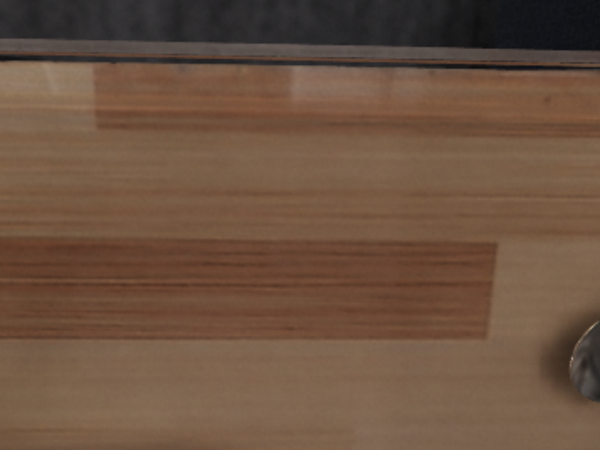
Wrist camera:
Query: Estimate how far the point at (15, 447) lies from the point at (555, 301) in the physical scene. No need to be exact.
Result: About 17 cm
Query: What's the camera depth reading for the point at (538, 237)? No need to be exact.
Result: About 23 cm
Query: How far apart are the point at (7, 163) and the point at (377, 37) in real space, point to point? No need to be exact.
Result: About 65 cm
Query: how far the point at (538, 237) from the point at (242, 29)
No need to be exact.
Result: About 61 cm
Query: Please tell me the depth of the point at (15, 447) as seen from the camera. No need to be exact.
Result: About 22 cm
